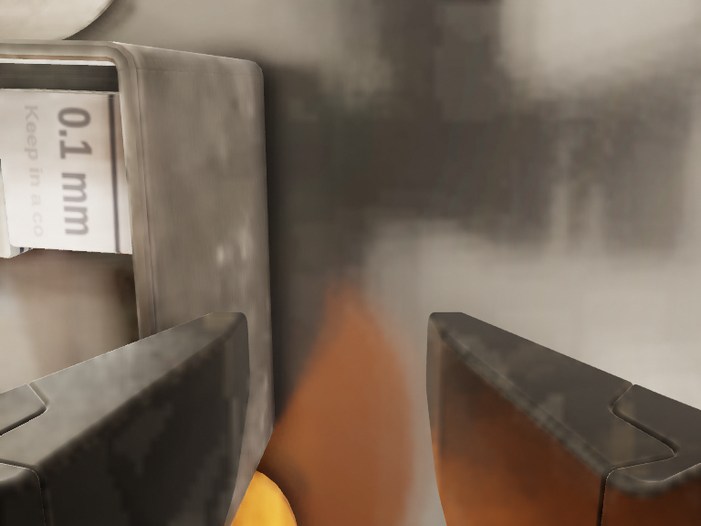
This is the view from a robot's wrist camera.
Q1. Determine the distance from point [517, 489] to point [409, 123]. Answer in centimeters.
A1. 10.7 centimetres.

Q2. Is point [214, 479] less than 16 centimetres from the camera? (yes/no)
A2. Yes.

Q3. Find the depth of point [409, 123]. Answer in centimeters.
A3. 15.4 centimetres.

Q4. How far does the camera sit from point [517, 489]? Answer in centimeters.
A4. 5.8 centimetres.

